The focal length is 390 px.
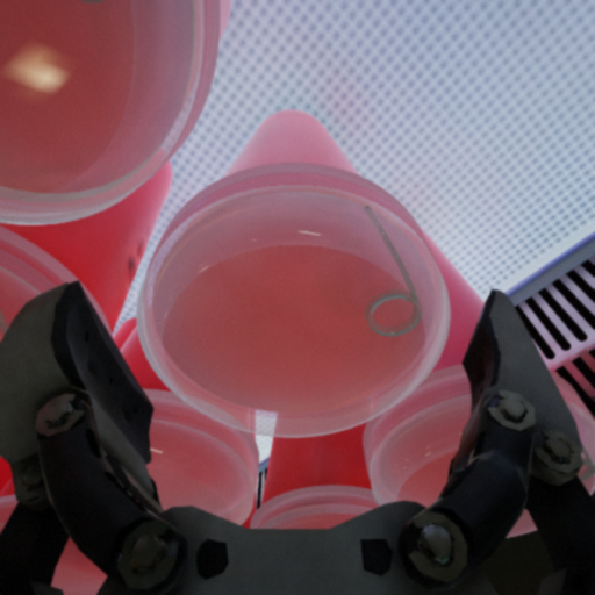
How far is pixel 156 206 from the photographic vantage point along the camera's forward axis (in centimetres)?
22.8

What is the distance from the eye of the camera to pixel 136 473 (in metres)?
0.097

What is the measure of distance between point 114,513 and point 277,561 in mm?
27

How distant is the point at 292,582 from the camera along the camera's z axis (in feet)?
0.197

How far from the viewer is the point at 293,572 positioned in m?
0.061

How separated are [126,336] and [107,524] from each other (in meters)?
0.288

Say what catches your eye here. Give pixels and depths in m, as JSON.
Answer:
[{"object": "pink cup", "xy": [344, 337], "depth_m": 0.105}]

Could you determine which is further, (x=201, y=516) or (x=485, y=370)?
(x=485, y=370)

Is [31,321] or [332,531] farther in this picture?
[31,321]

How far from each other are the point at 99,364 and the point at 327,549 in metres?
0.074

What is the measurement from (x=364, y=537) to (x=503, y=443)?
31 mm

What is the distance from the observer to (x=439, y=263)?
0.233 metres

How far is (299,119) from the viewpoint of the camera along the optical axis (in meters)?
0.214

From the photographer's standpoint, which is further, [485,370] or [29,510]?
[485,370]

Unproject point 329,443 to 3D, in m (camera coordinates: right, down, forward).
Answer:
(0.018, 0.083, 0.224)

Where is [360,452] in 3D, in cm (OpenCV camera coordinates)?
(3.6, 8.8, 22.4)

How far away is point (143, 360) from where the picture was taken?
0.585 feet

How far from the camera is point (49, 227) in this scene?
13.5cm
